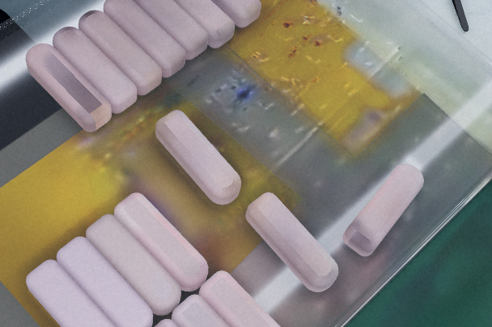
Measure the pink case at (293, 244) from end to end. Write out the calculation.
Actual size: about 9.6 cm
Edges: (254, 201), (330, 285)
Size in pixels = sqrt((330 - 254)^2 + (285 - 201)^2) = 113 px
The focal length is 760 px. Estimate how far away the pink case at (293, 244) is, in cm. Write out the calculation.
Distance from the camera = focal length * actual size / size in pixels = 760 * 9.6 / 113 = 64.6 cm
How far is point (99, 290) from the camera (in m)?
0.603
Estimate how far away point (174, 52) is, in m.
0.705
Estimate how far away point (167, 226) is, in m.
0.632
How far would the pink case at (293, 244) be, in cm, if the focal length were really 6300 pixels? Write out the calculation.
Distance from the camera = focal length * actual size / size in pixels = 6300 * 9.6 / 113 = 535.2 cm
